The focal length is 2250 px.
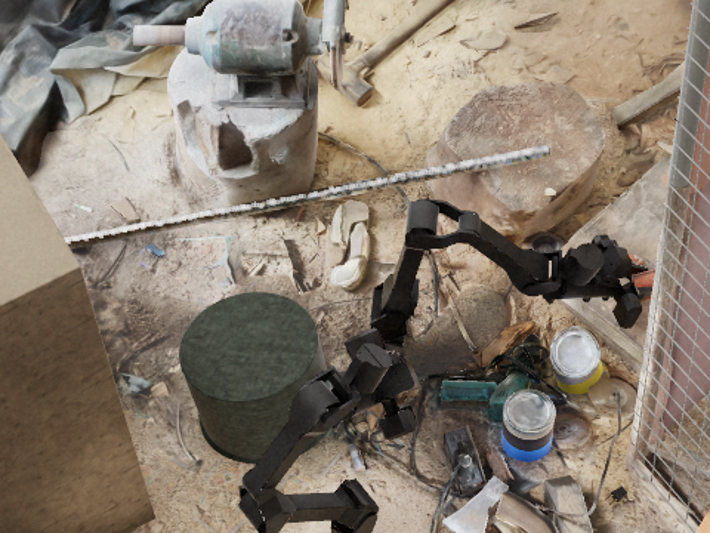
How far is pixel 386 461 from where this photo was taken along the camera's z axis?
419.5 centimetres

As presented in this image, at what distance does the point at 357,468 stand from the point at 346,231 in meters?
0.54

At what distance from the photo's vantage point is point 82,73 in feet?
15.24

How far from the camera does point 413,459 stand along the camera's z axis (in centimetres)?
419.7

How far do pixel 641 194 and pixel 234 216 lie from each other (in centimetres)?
80.3

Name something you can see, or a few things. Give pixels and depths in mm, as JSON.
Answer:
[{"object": "long metal strip", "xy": [161, 222], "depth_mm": 4454}, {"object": "sledge hammer", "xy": [395, 39], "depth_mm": 4746}, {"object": "brown wood offcut", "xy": [503, 345], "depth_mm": 4330}, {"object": "dark rectangular block", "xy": [457, 447], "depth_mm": 4181}]

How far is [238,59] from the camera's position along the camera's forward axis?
4205 millimetres

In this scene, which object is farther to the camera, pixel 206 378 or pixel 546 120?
pixel 546 120

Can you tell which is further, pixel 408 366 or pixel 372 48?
pixel 372 48

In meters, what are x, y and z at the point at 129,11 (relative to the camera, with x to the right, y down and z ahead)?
(-0.469, -0.531, 4.683)

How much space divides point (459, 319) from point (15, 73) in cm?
107.4

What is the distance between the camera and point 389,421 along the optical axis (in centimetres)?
379.3

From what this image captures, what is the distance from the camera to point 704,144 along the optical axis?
11.426 ft

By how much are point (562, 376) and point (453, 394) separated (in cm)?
20.9

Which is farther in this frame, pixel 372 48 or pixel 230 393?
pixel 372 48

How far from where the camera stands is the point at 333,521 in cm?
403.1

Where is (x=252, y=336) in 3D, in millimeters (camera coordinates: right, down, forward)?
(-185, 126, 4052)

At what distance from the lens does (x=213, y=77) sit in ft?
14.32
